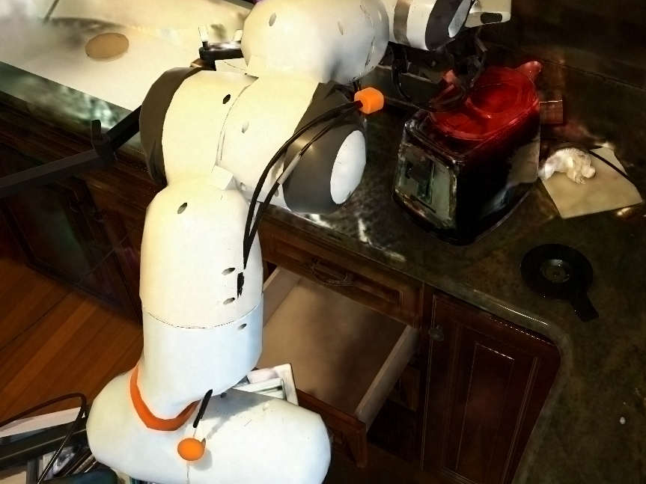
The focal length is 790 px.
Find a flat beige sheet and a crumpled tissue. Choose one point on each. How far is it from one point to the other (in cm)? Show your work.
Flat beige sheet: pixel (611, 187), depth: about 142.8 cm
Crumpled tissue: pixel (579, 157), depth: about 144.5 cm
Offset in the image plane: about 7.7 cm
Depth offset = 144.5 - 142.8 = 1.7 cm
Straight-line distance = sqrt(offset in the image plane^2 + depth offset^2) = sqrt(7.7^2 + 1.7^2) = 7.9 cm
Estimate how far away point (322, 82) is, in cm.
71.3
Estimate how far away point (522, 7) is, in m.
1.622
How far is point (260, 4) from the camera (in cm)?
72.3
